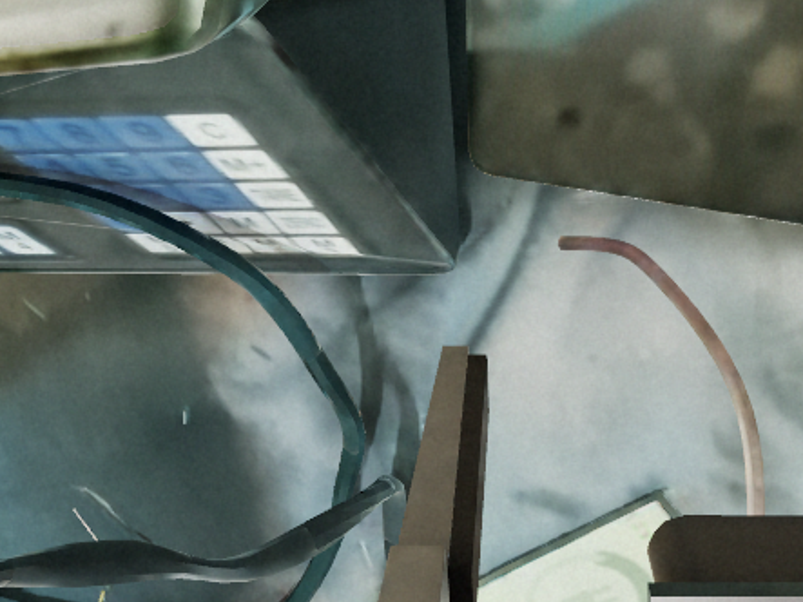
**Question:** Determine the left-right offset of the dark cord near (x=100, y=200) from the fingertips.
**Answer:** Left 10.7 cm.

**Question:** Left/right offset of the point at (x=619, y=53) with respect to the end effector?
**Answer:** Left 0.7 cm.

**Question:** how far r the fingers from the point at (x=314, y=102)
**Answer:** 7.5 cm.

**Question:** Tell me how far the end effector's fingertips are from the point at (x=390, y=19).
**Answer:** 8.9 cm.

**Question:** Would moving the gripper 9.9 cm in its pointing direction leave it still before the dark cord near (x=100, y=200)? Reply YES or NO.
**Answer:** NO.

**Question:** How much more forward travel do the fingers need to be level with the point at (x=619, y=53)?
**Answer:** 4.7 cm.

